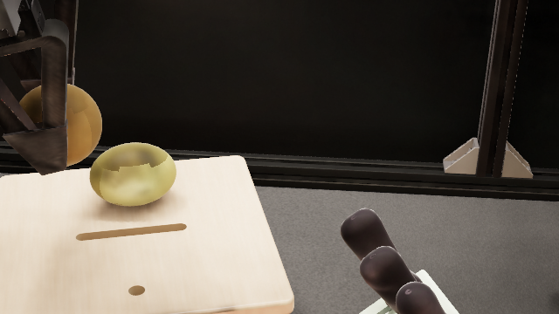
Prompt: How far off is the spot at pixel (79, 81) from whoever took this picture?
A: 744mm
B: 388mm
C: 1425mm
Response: A: 744mm

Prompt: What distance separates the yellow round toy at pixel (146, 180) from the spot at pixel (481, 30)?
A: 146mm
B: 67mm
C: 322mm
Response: C: 322mm

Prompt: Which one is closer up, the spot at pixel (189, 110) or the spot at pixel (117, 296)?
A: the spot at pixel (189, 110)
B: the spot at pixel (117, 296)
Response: B: the spot at pixel (117, 296)

